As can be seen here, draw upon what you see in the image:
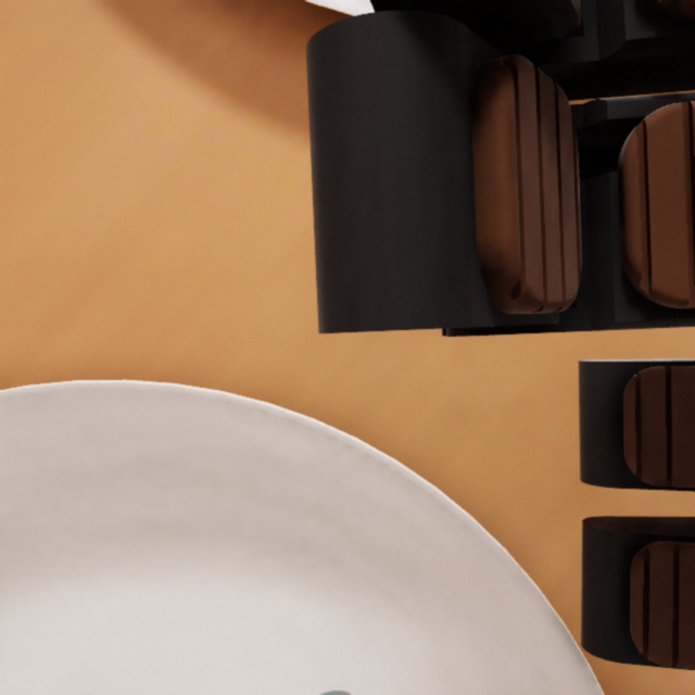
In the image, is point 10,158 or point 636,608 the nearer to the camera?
point 636,608

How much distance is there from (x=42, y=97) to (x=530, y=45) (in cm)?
14.6

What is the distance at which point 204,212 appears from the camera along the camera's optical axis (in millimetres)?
172

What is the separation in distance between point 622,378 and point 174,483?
0.09 metres

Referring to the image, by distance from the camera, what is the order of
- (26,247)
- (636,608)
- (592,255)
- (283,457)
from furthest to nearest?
1. (26,247)
2. (283,457)
3. (636,608)
4. (592,255)

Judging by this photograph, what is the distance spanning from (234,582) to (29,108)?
0.12m

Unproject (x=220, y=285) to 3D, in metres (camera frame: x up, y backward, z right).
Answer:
(0.015, -0.171, -0.030)

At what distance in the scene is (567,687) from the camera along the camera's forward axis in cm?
13.5

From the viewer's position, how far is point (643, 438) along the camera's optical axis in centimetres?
10.5

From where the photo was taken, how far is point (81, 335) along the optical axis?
0.17 metres

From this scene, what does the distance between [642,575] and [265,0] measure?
6.10 inches

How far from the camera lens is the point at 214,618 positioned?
0.16 meters

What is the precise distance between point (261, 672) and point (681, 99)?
14.1cm

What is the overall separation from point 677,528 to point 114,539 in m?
0.11

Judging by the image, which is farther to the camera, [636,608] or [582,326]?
[636,608]

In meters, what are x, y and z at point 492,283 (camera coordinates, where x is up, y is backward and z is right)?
(0.004, -0.047, 0.010)

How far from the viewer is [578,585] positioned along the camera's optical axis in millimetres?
171

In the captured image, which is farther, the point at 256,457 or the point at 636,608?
the point at 256,457

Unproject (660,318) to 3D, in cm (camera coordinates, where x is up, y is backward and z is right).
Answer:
(0.3, -6.3, 2.8)

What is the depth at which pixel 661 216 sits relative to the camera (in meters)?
0.06

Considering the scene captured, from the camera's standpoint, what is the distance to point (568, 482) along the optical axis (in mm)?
173

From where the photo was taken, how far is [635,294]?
0.207 ft

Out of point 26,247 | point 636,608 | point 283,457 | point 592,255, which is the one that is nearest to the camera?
point 592,255
